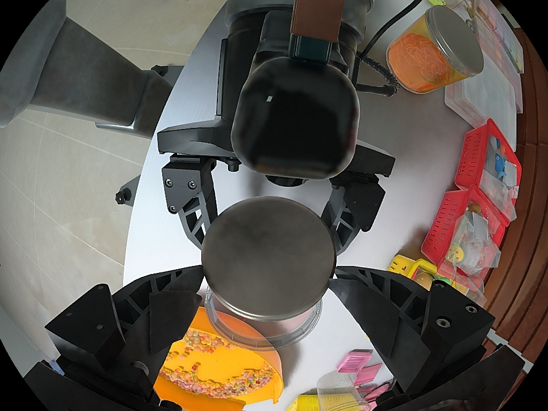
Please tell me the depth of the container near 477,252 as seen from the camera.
17.7 cm
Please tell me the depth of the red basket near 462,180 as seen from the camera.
20.7 cm
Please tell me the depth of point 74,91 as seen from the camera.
13.3 cm
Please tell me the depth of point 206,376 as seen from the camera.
26.8 cm
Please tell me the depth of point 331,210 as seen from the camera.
14.3 cm
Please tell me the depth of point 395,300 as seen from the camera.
7.8 cm
